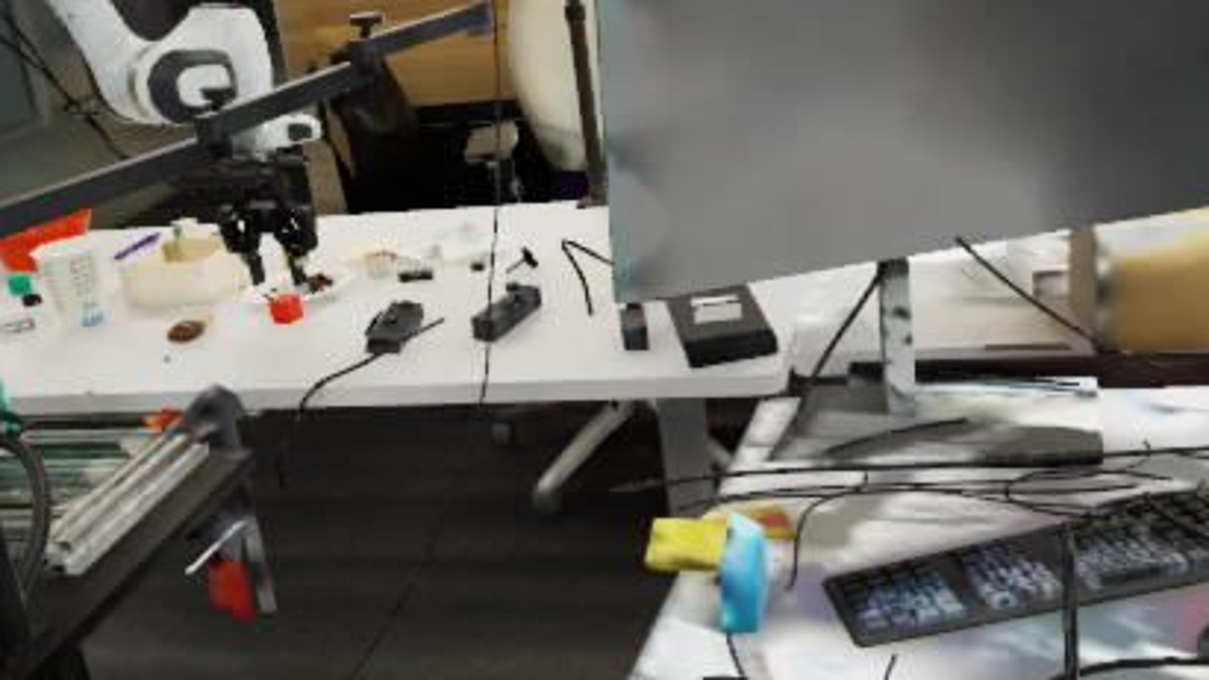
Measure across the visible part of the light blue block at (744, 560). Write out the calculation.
Real size ≈ 8.4 cm
Opposite edges: (744, 518), (744, 632)
Apparent size = 632 - 518 = 114 px
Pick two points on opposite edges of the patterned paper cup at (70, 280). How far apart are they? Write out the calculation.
Real size ≈ 13.6 cm
Opposite edges: (62, 238), (81, 332)
Apparent size = √((81 - 62)² + (332 - 238)²) = 96 px
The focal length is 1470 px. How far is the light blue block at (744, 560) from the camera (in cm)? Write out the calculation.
Depth = focal length · real size / apparent size = 1470 · 8.4 / 114 = 108.3 cm
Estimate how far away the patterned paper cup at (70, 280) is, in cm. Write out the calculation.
Depth = focal length · real size / apparent size = 1470 · 13.6 / 96 = 208.2 cm
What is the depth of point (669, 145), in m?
1.18
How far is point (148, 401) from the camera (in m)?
1.73
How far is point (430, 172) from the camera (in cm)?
362.5
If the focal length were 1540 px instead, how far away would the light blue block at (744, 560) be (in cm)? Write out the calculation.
Depth = focal length · real size / apparent size = 1540 · 8.4 / 114 = 113.5 cm
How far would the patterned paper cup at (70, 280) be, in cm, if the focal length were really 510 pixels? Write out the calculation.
Depth = focal length · real size / apparent size = 510 · 13.6 / 96 = 72.2 cm
